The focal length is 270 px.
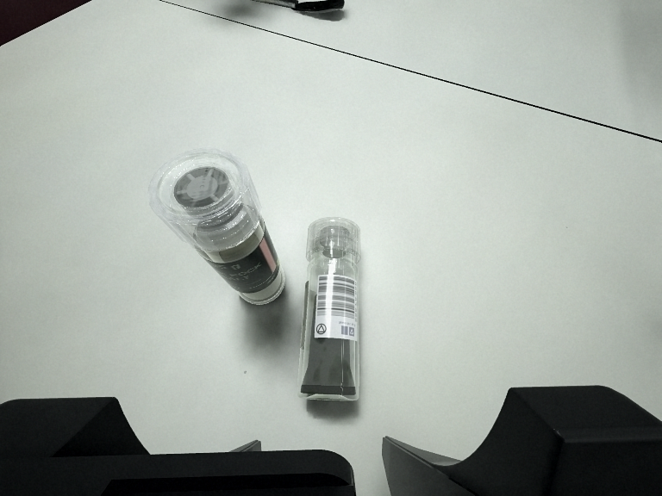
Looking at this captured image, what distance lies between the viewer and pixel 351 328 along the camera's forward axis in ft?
0.624

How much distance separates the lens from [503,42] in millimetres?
436

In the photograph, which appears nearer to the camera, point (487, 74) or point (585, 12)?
point (487, 74)

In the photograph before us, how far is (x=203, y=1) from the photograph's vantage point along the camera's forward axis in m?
0.499

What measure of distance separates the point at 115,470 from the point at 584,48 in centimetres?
67.5

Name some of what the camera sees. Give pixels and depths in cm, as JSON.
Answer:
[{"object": "clear spice shaker", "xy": [327, 239], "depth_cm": 21.4}]

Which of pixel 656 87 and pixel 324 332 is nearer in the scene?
pixel 324 332

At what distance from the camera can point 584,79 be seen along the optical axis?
0.390 m

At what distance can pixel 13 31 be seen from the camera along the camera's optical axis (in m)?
0.759

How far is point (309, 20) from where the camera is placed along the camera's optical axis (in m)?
0.468

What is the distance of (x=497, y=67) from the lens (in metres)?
0.404

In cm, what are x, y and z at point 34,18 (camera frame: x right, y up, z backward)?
(-85.8, 66.6, -78.6)

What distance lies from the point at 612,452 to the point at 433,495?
5.8 centimetres

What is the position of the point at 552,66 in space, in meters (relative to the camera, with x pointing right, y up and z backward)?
(0.330, 0.271, -0.405)

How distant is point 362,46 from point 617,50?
400 millimetres

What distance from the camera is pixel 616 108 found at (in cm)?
35.9

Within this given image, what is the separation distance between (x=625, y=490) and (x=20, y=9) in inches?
53.23

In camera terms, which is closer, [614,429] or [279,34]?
[614,429]
